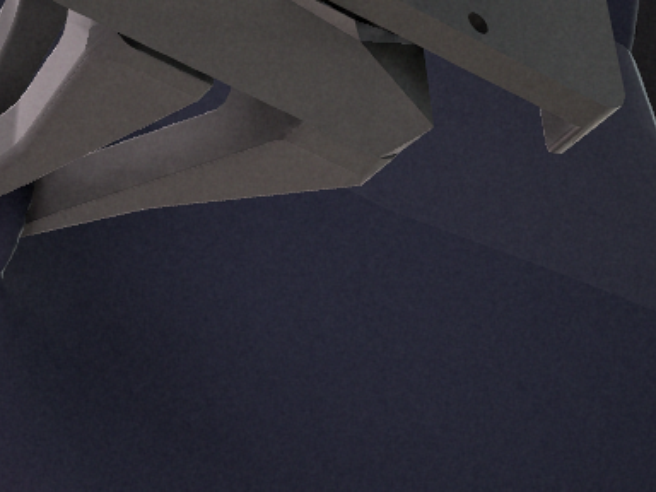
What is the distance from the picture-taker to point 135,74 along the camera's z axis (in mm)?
465

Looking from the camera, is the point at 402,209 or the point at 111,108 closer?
the point at 111,108

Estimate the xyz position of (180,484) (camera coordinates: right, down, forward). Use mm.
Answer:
(-26, 41, 546)

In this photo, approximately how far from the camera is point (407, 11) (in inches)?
18.16

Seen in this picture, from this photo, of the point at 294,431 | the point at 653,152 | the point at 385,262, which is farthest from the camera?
the point at 653,152

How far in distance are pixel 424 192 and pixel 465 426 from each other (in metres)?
0.056

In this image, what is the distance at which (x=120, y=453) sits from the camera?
541mm

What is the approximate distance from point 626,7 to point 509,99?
71 mm

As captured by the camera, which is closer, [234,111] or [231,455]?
[234,111]

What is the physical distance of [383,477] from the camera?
0.571 m

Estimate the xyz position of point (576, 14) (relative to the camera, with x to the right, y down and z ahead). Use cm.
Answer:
(3.9, -3.6, 49.2)

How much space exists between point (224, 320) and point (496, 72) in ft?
0.374

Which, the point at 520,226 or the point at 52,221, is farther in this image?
the point at 520,226

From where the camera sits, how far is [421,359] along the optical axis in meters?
0.594

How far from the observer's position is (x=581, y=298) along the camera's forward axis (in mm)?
631

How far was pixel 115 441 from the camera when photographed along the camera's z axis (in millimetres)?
542

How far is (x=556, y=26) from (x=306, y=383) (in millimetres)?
113

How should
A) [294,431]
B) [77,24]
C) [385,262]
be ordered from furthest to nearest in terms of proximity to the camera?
[385,262], [294,431], [77,24]

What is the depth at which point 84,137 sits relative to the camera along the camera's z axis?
490mm

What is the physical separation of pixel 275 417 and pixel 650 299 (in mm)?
112

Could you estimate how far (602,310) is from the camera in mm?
633

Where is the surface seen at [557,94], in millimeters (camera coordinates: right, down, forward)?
(35, -23, 479)

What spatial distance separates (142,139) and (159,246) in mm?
66
